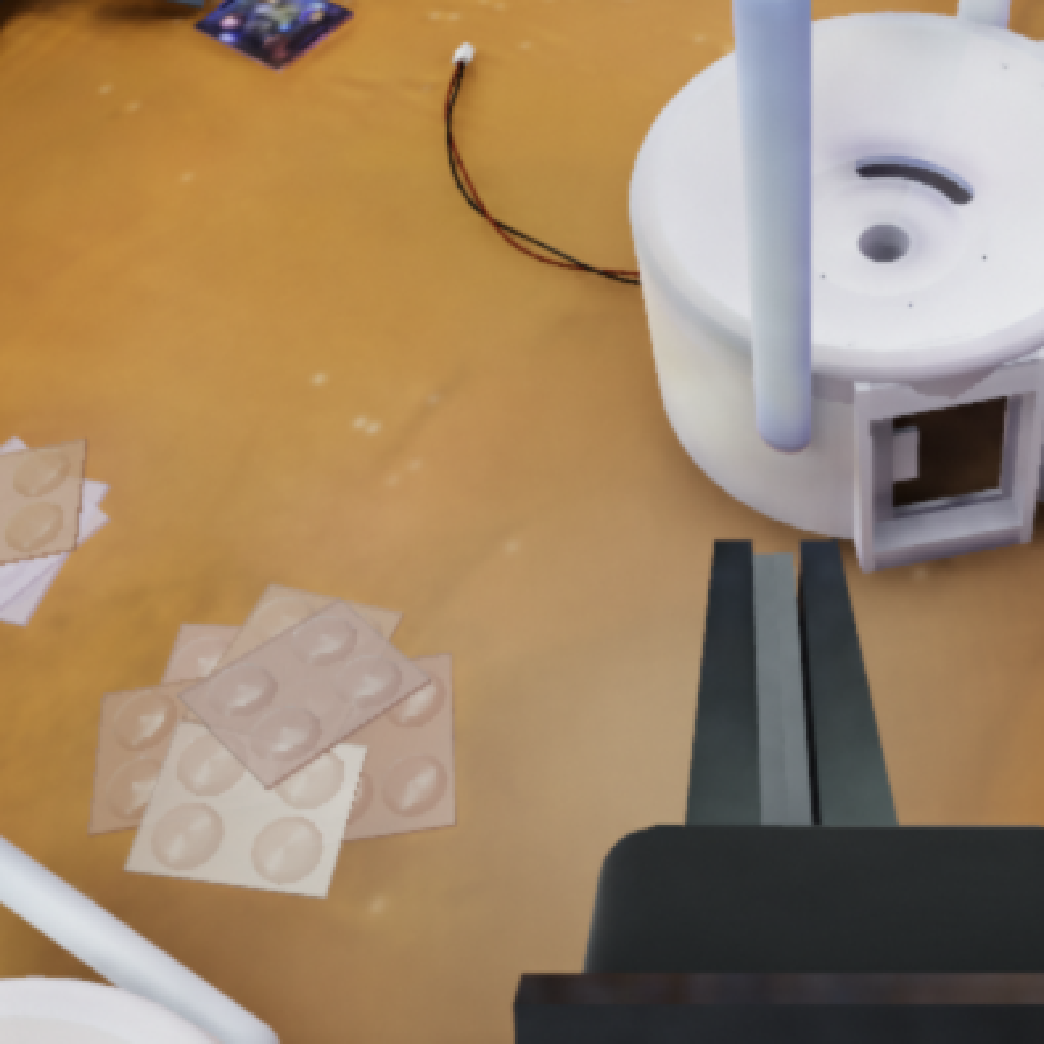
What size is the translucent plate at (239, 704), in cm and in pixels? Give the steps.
Real span ≈ 3.5 cm
Edge pixels: (222, 743), (382, 636)
Span in the image = sqrt((382 - 222)^2 + (743 - 636)^2) = 192 px
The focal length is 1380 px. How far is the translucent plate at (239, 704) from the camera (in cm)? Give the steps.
Depth = focal length * real span / span in the image = 1380 * 3.5 / 192 = 25.2 cm
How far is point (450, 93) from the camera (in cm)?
35.6
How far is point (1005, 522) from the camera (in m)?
0.266
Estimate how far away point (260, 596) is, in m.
0.279
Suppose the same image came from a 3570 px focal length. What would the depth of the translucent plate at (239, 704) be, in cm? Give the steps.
Depth = focal length * real span / span in the image = 3570 * 3.5 / 192 = 65.1 cm
